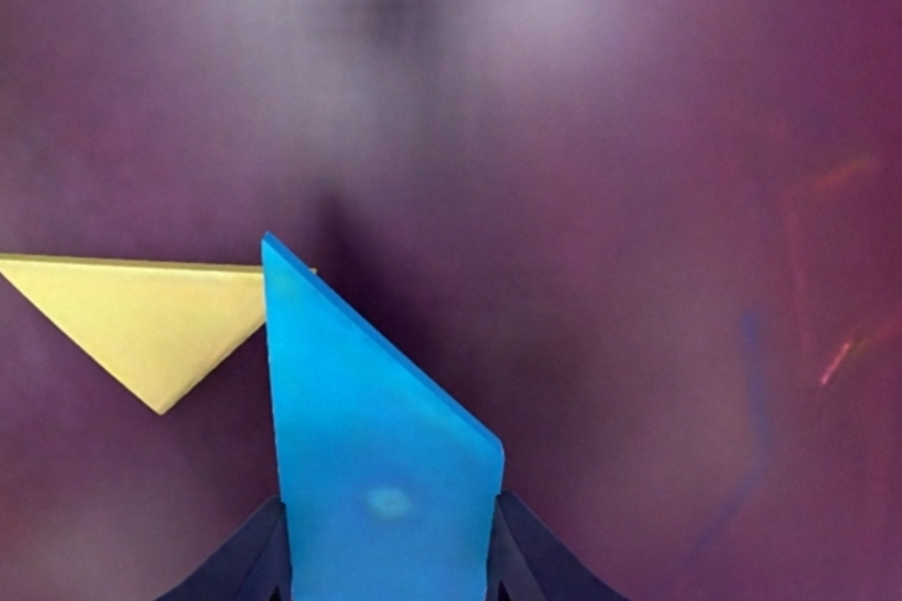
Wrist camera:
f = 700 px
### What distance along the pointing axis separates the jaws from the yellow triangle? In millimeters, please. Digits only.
31

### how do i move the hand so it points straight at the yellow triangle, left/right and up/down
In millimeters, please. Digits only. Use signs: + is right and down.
-40, -24

